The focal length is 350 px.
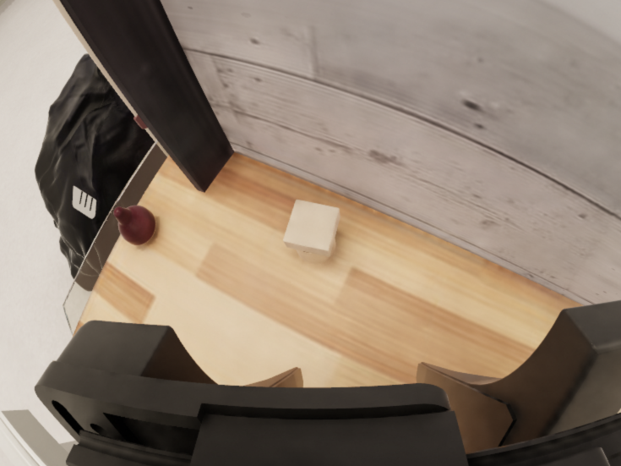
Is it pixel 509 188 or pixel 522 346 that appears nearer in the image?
pixel 509 188

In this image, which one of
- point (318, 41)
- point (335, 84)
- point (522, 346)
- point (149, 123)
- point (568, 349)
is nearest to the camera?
point (568, 349)

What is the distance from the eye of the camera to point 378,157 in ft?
0.617

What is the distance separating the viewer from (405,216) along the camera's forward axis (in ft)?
0.787

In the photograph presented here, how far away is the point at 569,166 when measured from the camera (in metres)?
0.112

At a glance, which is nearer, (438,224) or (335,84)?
(335,84)

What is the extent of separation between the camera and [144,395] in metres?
0.037

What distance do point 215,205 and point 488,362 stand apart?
236 millimetres

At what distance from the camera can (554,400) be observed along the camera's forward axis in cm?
4.4

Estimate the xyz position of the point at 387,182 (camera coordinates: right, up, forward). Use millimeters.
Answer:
(47, 31, 208)

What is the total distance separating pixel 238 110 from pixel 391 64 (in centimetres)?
12.3

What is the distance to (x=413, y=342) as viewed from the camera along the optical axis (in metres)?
0.221

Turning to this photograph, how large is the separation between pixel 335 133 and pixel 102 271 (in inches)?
8.91

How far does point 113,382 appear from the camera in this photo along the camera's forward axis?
39mm

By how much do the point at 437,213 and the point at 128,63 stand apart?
199 millimetres

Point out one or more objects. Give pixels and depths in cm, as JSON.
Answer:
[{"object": "plain wooden cube", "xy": [316, 233], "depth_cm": 20.9}]

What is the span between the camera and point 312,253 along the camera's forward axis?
0.717 feet

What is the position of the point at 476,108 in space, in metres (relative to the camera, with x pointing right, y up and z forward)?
(0.062, 0.048, 0.117)
